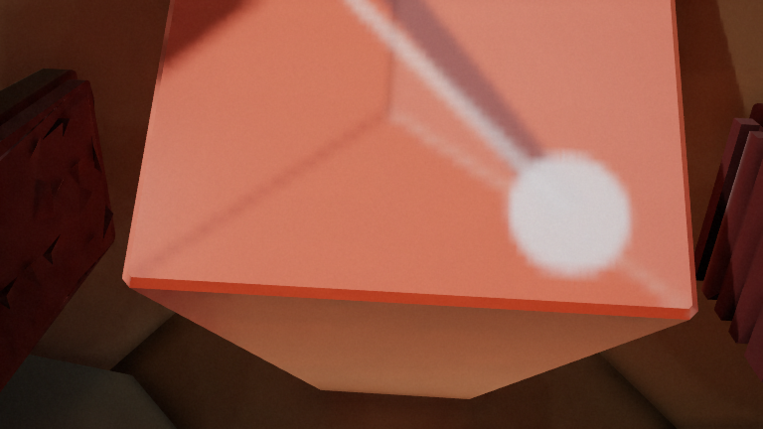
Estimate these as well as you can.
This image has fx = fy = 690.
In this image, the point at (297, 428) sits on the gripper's left.
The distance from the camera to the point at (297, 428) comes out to two hundred twenty-six millimetres.
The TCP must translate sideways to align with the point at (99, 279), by seventy-eight millimetres left.
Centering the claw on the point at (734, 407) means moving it eighty-five millimetres right and ninety-two millimetres down.
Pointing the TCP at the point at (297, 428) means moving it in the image down.
